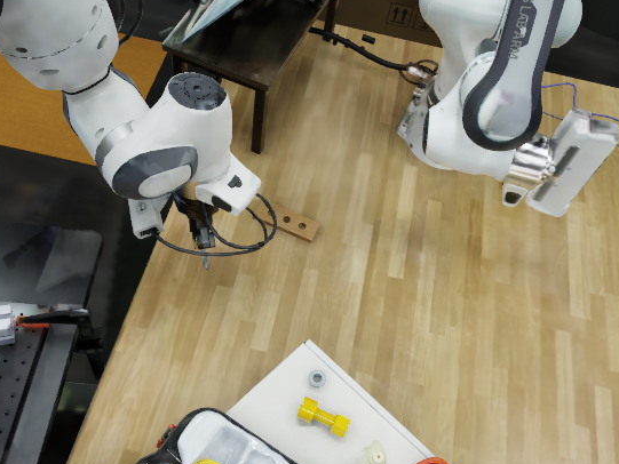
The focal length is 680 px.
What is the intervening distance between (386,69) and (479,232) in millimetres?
441

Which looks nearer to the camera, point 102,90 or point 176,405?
point 102,90

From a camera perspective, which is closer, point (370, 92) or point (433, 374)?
point (433, 374)

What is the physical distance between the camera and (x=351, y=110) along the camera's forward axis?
138.2cm

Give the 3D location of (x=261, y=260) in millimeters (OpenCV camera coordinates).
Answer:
(-82, 48, 1160)

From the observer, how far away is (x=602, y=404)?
3.551 ft

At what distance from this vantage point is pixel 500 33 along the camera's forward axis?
2.763 ft

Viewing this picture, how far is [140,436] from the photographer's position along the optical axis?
3.200ft

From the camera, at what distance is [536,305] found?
1171 mm

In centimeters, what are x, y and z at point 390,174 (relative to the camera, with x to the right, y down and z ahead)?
(15.6, -11.1, 129.8)

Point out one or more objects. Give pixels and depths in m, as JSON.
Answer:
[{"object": "wooden block", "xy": [292, 229], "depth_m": 1.190}, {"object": "bottle", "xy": [374, 461], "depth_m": 0.787}]

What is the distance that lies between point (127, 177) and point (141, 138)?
4.9 centimetres

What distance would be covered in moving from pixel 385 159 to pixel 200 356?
0.530m

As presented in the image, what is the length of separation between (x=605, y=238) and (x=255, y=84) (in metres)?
0.711

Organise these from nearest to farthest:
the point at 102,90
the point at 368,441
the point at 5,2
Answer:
the point at 5,2, the point at 102,90, the point at 368,441

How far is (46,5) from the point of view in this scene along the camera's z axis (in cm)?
55.5

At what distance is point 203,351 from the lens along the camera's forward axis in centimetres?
105.7

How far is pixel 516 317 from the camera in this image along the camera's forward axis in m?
1.154
